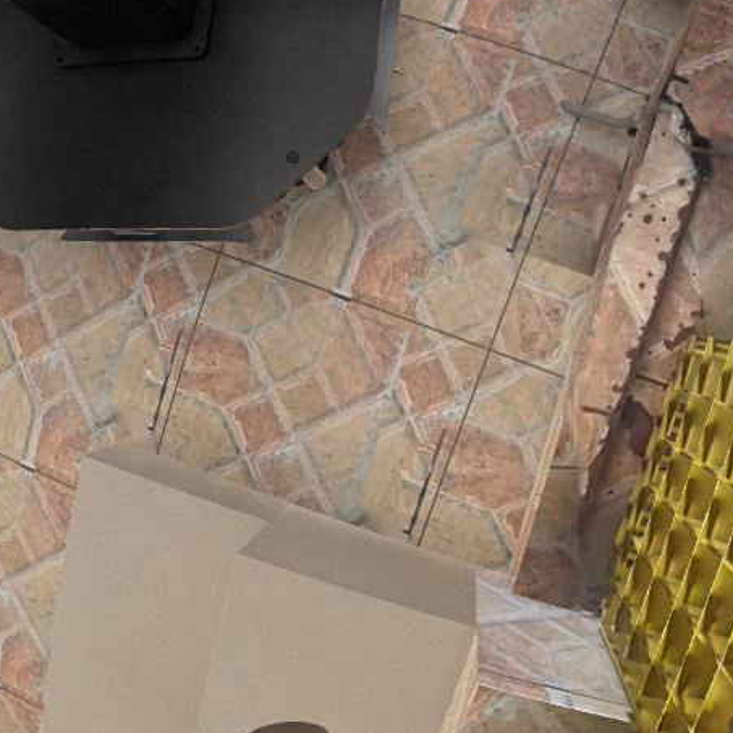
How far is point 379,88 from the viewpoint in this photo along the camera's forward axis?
0.839m

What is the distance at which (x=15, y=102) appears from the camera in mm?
774

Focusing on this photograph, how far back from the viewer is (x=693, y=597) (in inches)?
22.84

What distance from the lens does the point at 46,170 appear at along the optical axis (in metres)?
0.771

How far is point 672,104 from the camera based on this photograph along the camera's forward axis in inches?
30.28

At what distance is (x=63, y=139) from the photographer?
30.18 inches

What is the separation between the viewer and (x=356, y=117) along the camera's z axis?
0.723 metres
